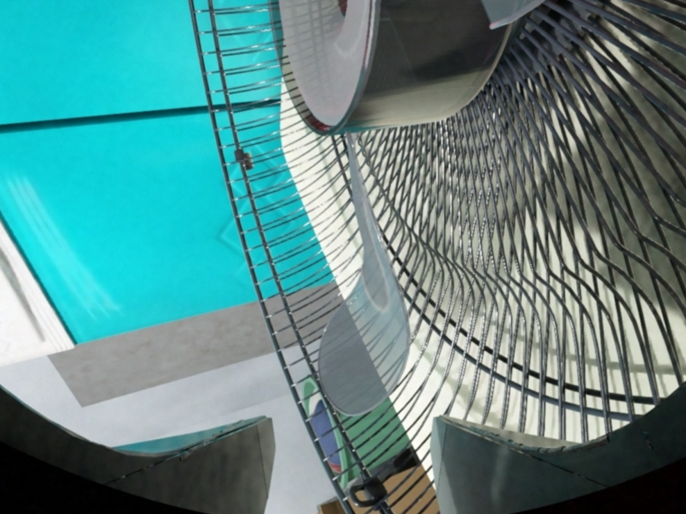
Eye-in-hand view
camera depth of the black wire grille at (518, 24) ... 0.129 metres
the point at (63, 306) z distance from camera ... 0.602 metres
the point at (419, 170) depth ... 0.200 metres
the point at (419, 170) distance from the black wire grille at (518, 24) ... 0.078 metres
closer to camera (the point at (89, 304) vs the point at (103, 51)) ... the point at (103, 51)
the point at (141, 206) z-depth ... 0.532 metres
